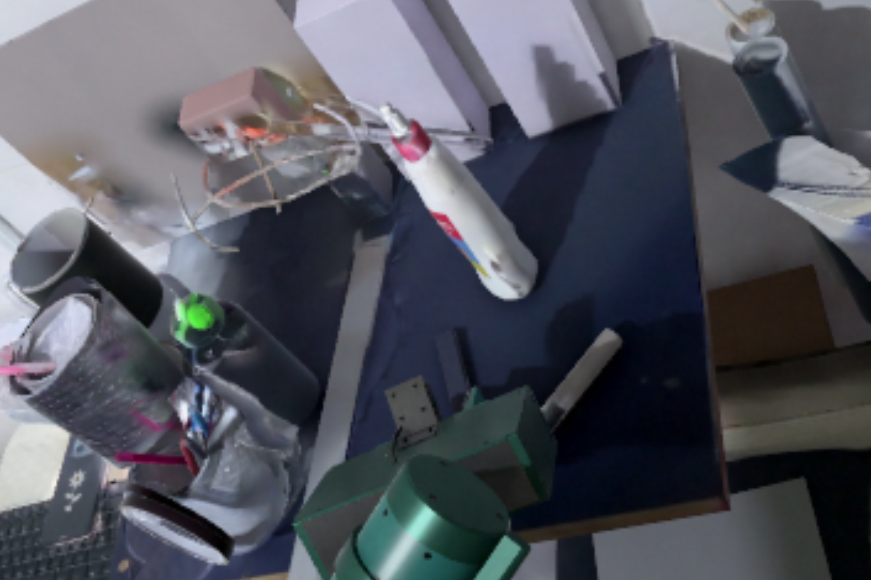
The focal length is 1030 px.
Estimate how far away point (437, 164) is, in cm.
73.6
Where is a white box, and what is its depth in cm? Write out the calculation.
Location: (383, 58)
Opposite edges: (343, 91), (441, 32)
Size in pixels = sqrt((441 - 343)^2 + (91 - 32)^2) = 114 px
Physical size: about 9.8 cm
Distance = focal length * physical size / size in pixels = 1030 * 9.8 / 114 = 88.5 cm
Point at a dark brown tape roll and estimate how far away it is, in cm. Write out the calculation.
Location: (191, 526)
Opposite edges: (121, 501), (231, 557)
Size in pixels = sqrt((231 - 121)^2 + (557 - 501)^2) = 123 px
Physical size: about 8.9 cm
Distance = focal length * physical size / size in pixels = 1030 * 8.9 / 123 = 74.5 cm
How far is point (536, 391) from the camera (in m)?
0.764
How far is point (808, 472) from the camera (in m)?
0.978
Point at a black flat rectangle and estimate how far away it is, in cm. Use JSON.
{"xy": [842, 509], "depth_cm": 94.5}
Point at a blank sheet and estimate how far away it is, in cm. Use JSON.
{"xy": [776, 573], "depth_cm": 94.2}
